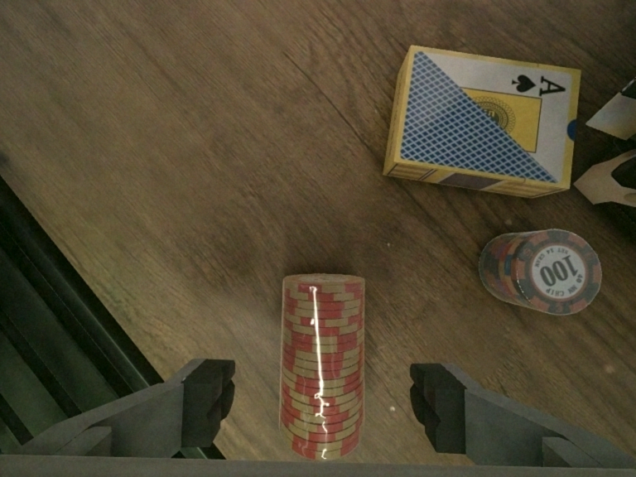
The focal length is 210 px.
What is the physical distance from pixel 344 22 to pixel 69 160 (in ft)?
0.633

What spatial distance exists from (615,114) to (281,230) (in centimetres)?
16.4

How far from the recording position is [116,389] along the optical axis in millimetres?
125

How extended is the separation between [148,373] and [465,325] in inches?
7.50

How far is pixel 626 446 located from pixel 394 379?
134 millimetres

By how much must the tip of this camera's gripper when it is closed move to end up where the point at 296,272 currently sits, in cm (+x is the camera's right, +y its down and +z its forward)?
(-1.4, -3.3, 4.7)

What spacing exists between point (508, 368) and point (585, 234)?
92 mm

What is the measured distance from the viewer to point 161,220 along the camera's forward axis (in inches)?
5.08

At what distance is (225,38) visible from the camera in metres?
0.135

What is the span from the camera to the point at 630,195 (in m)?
0.108

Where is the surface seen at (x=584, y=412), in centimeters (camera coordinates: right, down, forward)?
(15.1, 9.9, 12.0)

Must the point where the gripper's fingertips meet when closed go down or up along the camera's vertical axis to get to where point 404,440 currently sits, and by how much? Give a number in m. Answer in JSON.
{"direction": "down", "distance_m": 0.062}

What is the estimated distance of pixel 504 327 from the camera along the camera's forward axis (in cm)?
12.4

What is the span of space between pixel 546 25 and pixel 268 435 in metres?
0.302

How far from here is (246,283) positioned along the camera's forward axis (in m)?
0.126

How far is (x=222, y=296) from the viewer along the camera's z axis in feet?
0.414

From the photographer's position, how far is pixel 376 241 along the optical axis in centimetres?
12.7

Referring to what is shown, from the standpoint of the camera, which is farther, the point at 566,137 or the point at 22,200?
the point at 22,200

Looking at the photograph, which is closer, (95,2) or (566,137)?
(566,137)

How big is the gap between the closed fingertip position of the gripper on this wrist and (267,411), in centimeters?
7.0

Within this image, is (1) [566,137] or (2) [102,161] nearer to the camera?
(1) [566,137]

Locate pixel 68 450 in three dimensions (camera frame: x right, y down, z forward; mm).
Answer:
(-46, 39, 39)

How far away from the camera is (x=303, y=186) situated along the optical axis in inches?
5.09

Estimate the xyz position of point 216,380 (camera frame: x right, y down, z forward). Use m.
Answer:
(-0.031, 0.043, 0.065)

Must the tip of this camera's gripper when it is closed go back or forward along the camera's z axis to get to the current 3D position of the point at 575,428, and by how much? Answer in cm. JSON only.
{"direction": "back", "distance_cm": 3.4}
